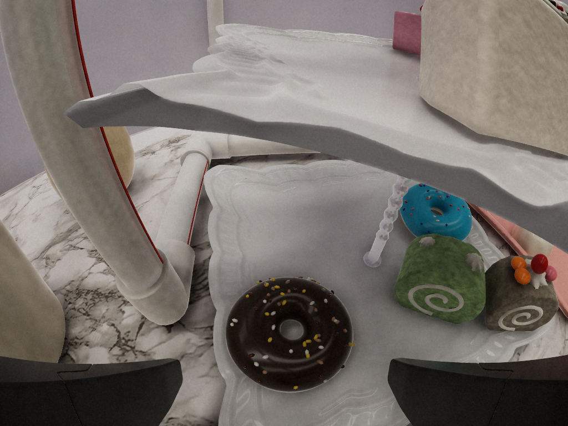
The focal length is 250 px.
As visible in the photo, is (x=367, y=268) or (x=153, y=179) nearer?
(x=367, y=268)

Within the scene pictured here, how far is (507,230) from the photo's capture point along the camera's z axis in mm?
198

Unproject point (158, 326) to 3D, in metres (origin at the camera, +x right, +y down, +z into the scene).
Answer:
(-0.083, 0.075, 0.142)

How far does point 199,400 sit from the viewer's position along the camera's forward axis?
0.363 feet

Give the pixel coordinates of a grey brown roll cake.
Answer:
(530, 298)

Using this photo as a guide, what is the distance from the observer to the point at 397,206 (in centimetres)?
13.6

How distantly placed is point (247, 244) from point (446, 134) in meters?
0.160

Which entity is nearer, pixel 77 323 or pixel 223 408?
pixel 223 408

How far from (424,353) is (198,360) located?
135 mm

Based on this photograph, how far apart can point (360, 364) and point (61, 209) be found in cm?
33.8

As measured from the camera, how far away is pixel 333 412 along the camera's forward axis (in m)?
0.097

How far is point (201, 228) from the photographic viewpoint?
0.207m

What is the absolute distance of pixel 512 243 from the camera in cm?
17.8

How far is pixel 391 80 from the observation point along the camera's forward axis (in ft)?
0.267

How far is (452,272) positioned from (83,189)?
173 mm

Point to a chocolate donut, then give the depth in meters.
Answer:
[297, 298], 0.131 meters

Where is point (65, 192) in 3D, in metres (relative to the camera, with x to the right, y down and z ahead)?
(-0.074, -0.007, 0.064)

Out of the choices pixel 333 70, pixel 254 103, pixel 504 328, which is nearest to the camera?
pixel 254 103

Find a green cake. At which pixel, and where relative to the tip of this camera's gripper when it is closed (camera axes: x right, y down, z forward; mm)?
(446, 265), offset (91, -28, 44)

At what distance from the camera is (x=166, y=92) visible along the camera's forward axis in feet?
0.051
